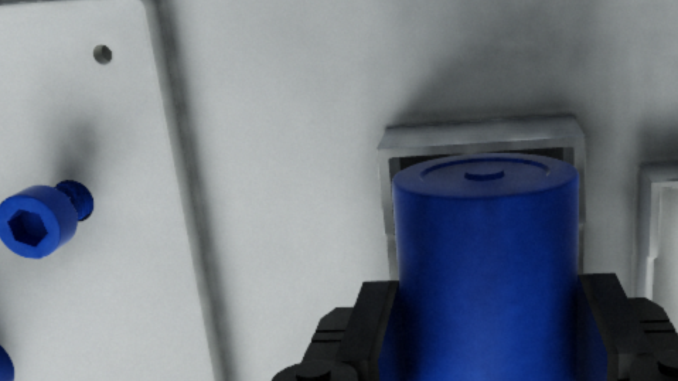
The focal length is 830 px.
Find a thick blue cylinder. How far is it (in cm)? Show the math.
Position in the image: (490, 380)
Endpoints: (401, 325), (577, 325)
Span in the image = 577 - 401 = 176 px
Physical span ≈ 3.2 cm
Distance = focal length · physical span / span in the image = 830 · 3.2 / 176 = 15.1 cm
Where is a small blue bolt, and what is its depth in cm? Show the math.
Position in the image: (31, 221)
Endpoints: (30, 187), (60, 247)
Span in the image = √((60 - 30)² + (247 - 187)²) = 67 px
Physical span ≈ 1.3 cm
Distance = focal length · physical span / span in the image = 830 · 1.3 / 67 = 16.1 cm
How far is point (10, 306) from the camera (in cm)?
18.6
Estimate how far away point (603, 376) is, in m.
0.123
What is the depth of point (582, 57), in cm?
16.6
